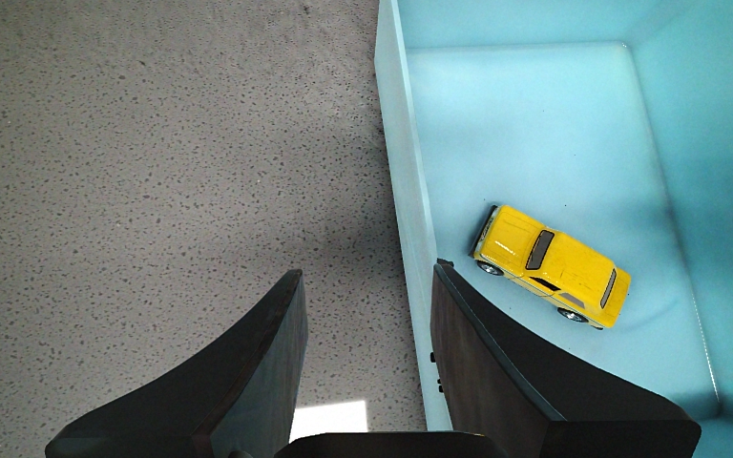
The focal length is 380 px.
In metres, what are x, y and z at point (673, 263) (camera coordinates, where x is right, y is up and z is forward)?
(0.232, -0.026, 0.292)

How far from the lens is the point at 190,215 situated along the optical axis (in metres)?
0.257

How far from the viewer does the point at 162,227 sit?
25.4 centimetres

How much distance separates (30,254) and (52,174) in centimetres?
5.3

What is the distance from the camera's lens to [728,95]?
254mm

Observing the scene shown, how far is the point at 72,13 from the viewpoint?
27.1 cm

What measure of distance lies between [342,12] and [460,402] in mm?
298

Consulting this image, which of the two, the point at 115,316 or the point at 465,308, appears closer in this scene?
the point at 465,308

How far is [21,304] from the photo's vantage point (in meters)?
0.235

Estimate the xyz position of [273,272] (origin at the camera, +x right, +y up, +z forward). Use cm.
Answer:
(-6.2, -2.9, 25.8)

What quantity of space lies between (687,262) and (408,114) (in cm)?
25.9

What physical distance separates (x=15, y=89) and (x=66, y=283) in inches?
5.39

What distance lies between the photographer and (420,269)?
0.207 m

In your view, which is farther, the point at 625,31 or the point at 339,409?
the point at 625,31

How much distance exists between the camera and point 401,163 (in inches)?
8.87

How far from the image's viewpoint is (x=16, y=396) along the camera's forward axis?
0.227 metres

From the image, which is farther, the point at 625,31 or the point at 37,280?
the point at 625,31
